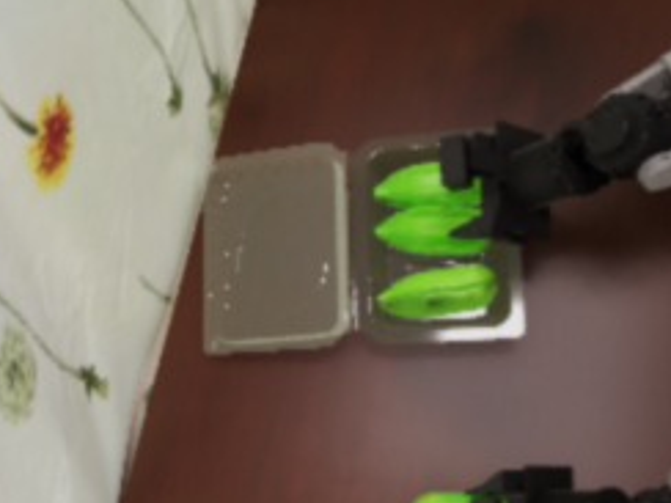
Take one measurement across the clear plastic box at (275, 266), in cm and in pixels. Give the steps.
Real size ~ 22.4 cm
Edges: (273, 148), (278, 348)
Size in pixels = sqrt((278 - 273)**2 + (348 - 148)**2) = 200 px
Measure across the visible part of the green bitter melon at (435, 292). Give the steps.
Real size ~ 12.8 cm
Edges: (377, 301), (497, 284)
Size in pixels = sqrt((497 - 377)**2 + (301 - 284)**2) = 121 px
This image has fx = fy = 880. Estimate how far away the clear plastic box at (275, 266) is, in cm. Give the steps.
Depth = focal length * real size / size in pixels = 880 * 22.4 / 200 = 98.6 cm
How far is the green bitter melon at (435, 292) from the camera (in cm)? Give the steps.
Depth = focal length * real size / size in pixels = 880 * 12.8 / 121 = 93.1 cm
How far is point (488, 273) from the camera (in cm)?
92.6
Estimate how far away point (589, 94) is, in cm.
97.5
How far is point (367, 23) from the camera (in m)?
1.018
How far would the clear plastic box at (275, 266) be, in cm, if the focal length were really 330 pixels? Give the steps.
Depth = focal length * real size / size in pixels = 330 * 22.4 / 200 = 37.0 cm
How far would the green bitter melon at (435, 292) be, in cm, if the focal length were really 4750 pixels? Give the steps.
Depth = focal length * real size / size in pixels = 4750 * 12.8 / 121 = 502.5 cm
